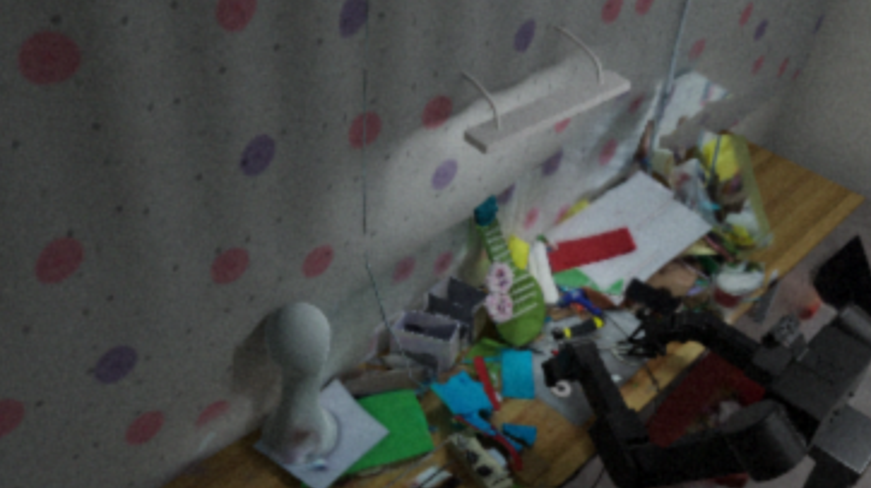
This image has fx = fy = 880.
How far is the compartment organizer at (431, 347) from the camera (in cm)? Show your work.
Physical size ≈ 26.8 cm
Edges: (411, 360), (469, 286)
Apparent size = √((469 − 411)² + (360 − 286)²) = 94 px
Depth = focal length × physical size ÷ apparent size = 880 × 26.8 ÷ 94 = 250.9 cm
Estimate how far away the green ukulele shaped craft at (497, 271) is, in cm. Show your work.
Physical size ≈ 35.7 cm
Edges: (475, 226), (531, 338)
Apparent size = √((531 − 475)² + (338 − 226)²) = 125 px
Depth = focal length × physical size ÷ apparent size = 880 × 35.7 ÷ 125 = 251.3 cm
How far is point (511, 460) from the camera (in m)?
2.11
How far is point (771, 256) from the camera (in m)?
2.83
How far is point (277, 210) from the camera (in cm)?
182.8
